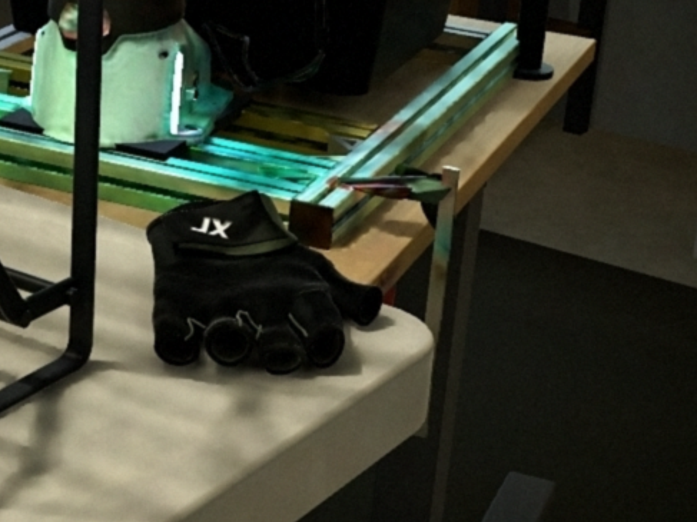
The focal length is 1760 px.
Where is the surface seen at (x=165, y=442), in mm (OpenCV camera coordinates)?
(-92, 91, 876)

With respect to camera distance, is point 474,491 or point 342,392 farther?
point 474,491

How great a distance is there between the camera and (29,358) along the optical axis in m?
0.951

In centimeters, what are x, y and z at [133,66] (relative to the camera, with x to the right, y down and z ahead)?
(-19.4, -17.6, 158.2)

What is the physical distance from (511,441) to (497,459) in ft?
0.239

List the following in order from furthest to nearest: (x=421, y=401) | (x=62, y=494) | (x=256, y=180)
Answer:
(x=256, y=180), (x=421, y=401), (x=62, y=494)

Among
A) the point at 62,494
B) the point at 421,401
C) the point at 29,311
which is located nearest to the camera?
the point at 62,494

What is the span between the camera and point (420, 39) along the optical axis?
1971 mm

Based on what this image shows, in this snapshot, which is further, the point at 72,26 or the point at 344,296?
the point at 72,26

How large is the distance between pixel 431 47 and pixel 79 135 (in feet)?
4.061

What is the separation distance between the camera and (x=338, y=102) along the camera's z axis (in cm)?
192.2

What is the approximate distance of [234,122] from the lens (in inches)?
68.61

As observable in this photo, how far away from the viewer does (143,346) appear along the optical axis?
0.977 metres

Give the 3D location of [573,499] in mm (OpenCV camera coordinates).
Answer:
(334, 355, 2631)

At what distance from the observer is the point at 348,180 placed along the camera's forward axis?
156.6 centimetres

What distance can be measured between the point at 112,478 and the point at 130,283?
0.239m

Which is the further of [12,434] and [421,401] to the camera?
[421,401]

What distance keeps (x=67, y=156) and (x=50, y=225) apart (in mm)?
458

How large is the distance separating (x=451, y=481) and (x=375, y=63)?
3.259 feet

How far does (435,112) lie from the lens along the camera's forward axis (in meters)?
1.787

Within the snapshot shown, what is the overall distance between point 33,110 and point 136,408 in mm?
788

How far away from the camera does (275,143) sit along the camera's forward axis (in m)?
1.735

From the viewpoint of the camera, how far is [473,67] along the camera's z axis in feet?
6.500
